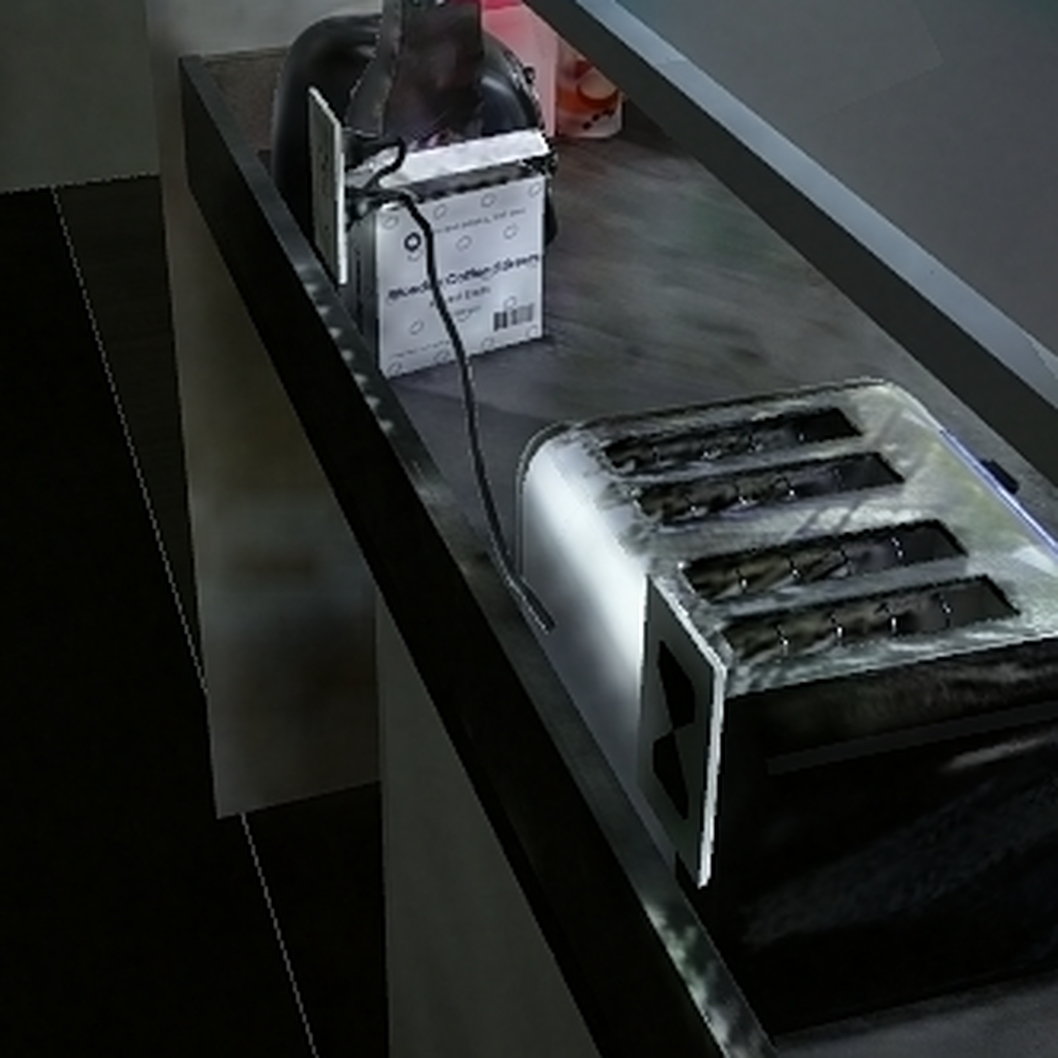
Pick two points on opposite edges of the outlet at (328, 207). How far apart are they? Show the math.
Physical size: about 11.8 cm
Endpoints: (324, 98), (332, 273)
Size in pixels = sqrt((332 - 324)^2 + (273 - 98)^2) = 175 px
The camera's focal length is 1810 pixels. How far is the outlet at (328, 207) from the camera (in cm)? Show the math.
Depth = focal length * physical size / size in pixels = 1810 * 11.8 / 175 = 122.0 cm
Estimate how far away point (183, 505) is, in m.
2.766
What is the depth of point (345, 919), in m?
2.033
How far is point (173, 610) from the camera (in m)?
2.536
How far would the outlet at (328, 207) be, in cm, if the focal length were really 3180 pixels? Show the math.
Depth = focal length * physical size / size in pixels = 3180 * 11.8 / 175 = 214.4 cm
